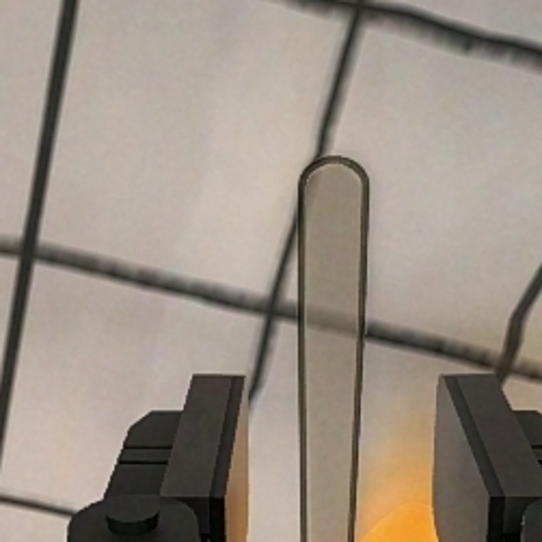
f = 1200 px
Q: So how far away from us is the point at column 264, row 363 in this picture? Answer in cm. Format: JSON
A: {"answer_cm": 19}
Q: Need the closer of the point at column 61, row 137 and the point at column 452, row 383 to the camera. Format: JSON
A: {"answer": "point at column 452, row 383"}
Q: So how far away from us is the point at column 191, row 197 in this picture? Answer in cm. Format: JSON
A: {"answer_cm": 18}
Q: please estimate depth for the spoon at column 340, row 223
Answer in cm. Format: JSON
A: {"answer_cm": 18}
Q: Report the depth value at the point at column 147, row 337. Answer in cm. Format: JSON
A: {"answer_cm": 19}
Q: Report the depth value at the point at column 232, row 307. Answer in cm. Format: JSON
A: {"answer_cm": 18}
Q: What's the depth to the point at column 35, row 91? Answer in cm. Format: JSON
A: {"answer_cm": 17}
